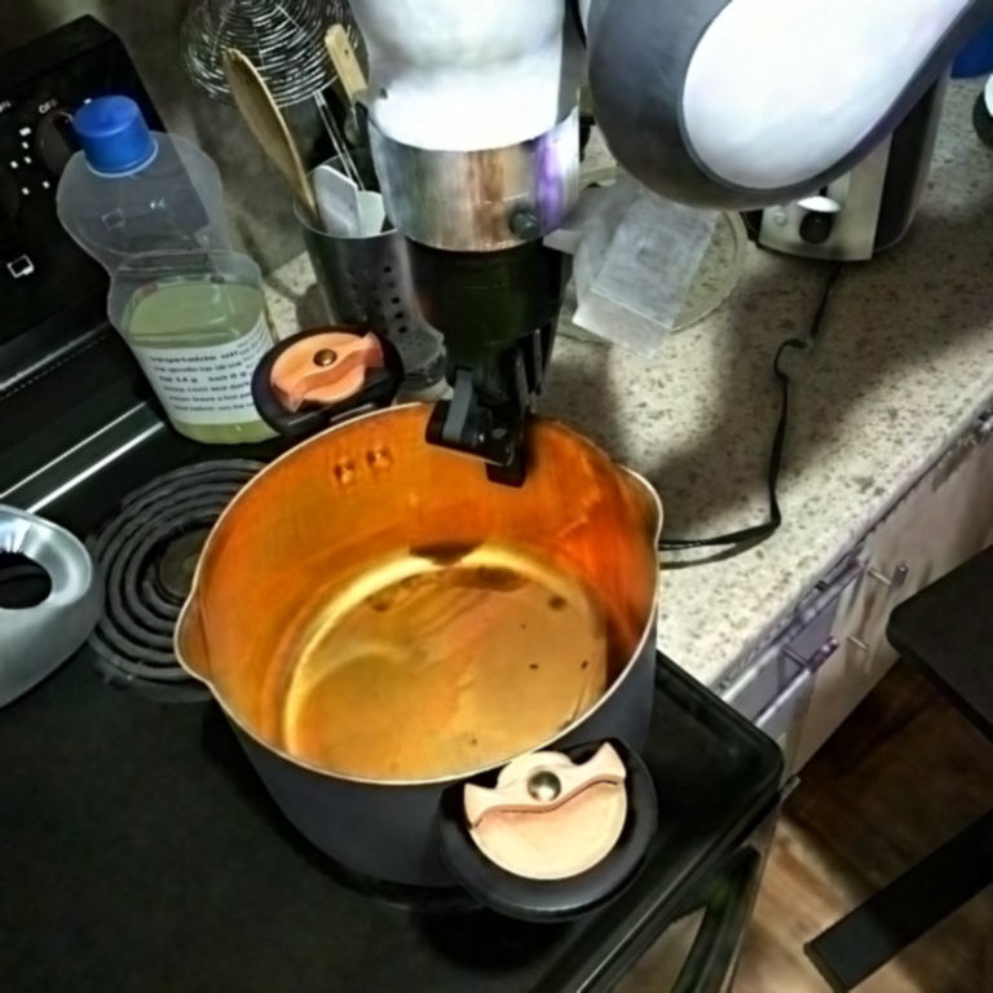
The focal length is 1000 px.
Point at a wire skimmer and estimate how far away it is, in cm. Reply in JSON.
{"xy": [202, 13], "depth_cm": 76.8}
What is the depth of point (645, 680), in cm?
46.8
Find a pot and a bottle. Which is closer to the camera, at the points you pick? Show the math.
Pot: at (339, 623), depth ≈ 61.4 cm
Bottle: at (208, 365), depth ≈ 71.2 cm
Depths: 61.4 < 71.2
Closer to the camera: pot
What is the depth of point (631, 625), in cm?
57.7
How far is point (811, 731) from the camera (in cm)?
123.9
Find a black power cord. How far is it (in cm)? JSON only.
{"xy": [779, 448], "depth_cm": 78.0}
